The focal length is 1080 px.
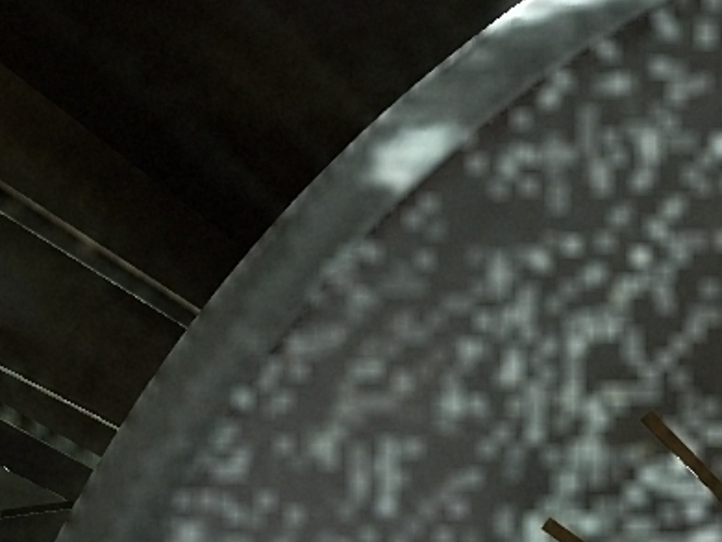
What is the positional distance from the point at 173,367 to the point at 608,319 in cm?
7.1

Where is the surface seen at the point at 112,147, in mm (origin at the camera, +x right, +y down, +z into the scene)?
(-258, -130, 1175)

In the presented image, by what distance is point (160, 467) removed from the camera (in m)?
0.159

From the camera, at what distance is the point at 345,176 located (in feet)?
0.547

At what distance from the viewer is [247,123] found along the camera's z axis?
1.026m

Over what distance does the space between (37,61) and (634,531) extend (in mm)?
953

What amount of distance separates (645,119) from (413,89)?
0.119 ft

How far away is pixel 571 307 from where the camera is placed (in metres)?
0.176

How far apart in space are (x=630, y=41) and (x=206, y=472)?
86 millimetres

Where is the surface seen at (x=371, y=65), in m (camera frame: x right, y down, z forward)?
(0.009, -0.164, 0.870)

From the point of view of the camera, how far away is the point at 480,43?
16.3cm

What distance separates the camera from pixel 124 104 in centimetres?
107.7

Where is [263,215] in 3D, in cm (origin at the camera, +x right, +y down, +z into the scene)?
(-10.4, -6.0, 120.2)

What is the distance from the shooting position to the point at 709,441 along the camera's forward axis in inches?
8.07

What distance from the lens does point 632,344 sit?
185 mm

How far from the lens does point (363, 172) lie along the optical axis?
0.164 m
